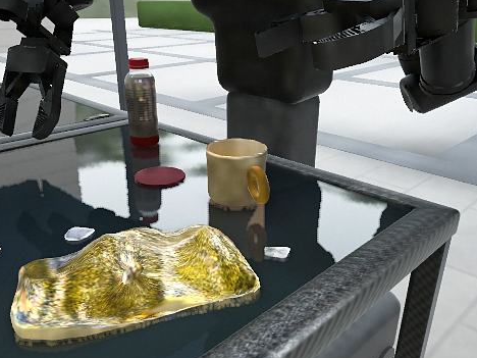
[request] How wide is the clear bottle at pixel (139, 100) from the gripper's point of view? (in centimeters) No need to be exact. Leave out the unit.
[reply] 6
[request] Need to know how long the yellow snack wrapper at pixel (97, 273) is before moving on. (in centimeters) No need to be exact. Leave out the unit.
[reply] 24
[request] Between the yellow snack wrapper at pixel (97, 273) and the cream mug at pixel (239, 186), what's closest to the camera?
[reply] yellow snack wrapper
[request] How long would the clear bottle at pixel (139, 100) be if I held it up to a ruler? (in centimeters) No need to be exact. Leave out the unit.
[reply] 15
